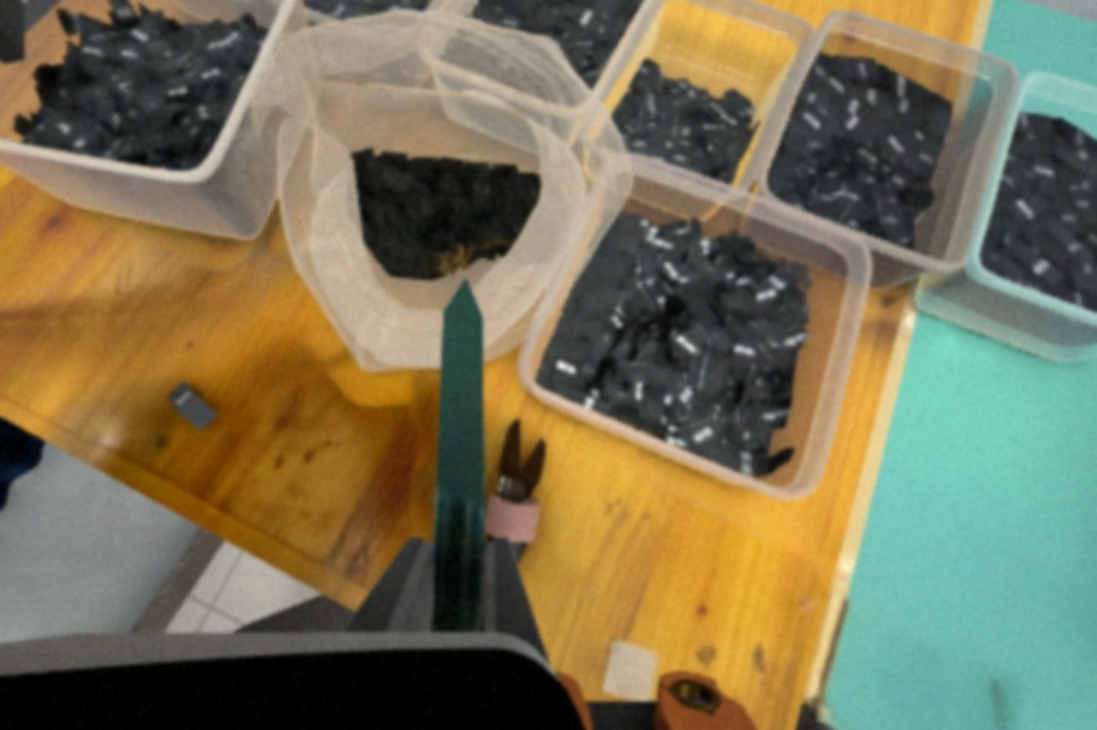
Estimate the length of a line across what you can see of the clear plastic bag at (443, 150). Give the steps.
Physical size: about 17.4 cm
Endpoints: (404, 8), (501, 353)
Apparent size = sqrt((501 - 404)^2 + (353 - 8)^2) = 358 px
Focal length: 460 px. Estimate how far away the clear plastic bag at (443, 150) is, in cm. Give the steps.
Depth = focal length * physical size / apparent size = 460 * 17.4 / 358 = 22.4 cm
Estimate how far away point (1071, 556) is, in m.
0.258
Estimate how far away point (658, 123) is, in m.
0.322
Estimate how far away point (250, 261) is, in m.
0.307
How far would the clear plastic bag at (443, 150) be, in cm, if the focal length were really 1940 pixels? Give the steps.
Depth = focal length * physical size / apparent size = 1940 * 17.4 / 358 = 94.3 cm
